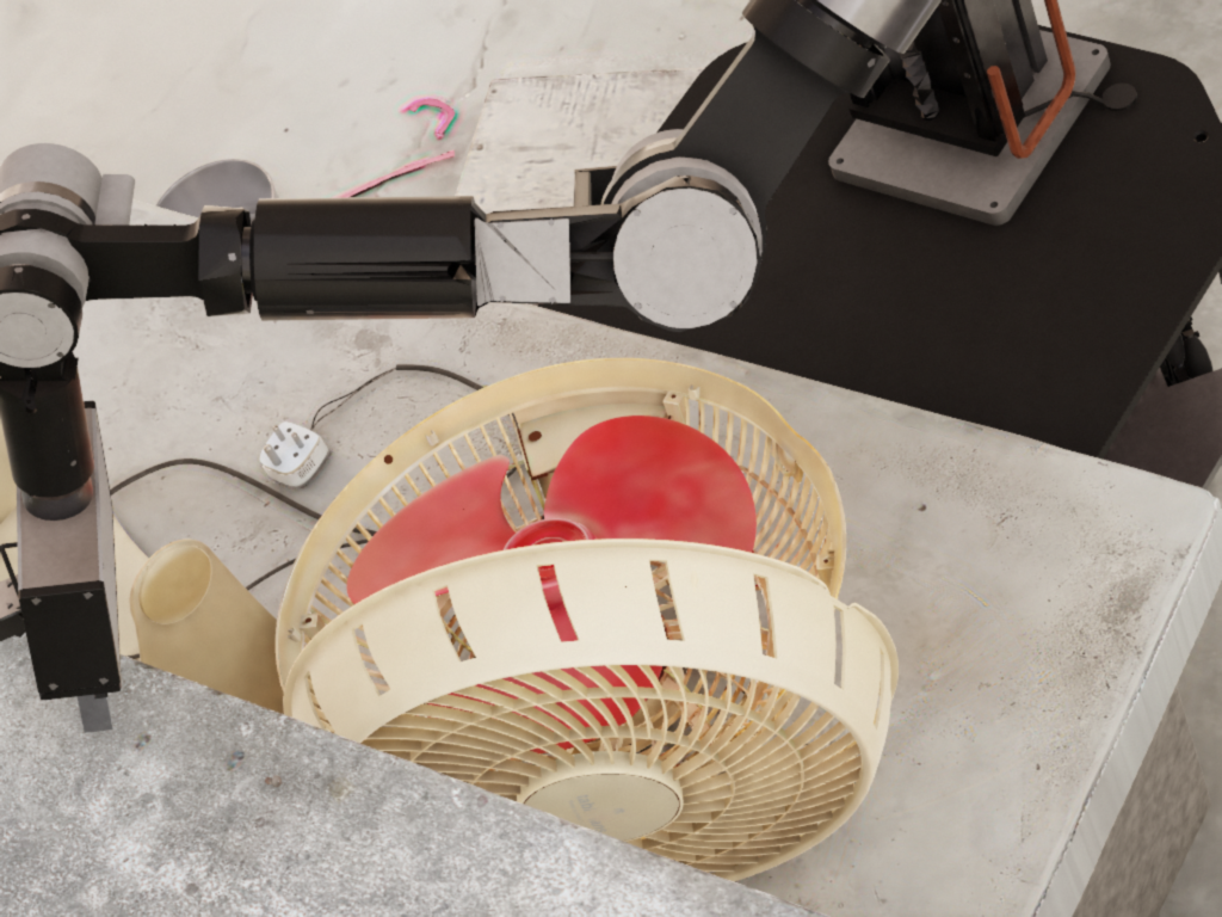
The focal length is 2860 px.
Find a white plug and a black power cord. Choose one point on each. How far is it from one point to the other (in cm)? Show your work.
White plug: at (281, 459), depth ≈ 225.6 cm
Black power cord: at (252, 482), depth ≈ 226.8 cm
Gap in the image plane ≈ 3.1 cm
Depth gap = 226.8 − 225.6 = 1.2 cm
Distance = √(gap in the image plane² + depth gap²) = √(3.1² + 1.2²) = 3.3 cm
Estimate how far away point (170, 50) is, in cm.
324.4
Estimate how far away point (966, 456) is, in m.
2.081
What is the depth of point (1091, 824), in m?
1.900
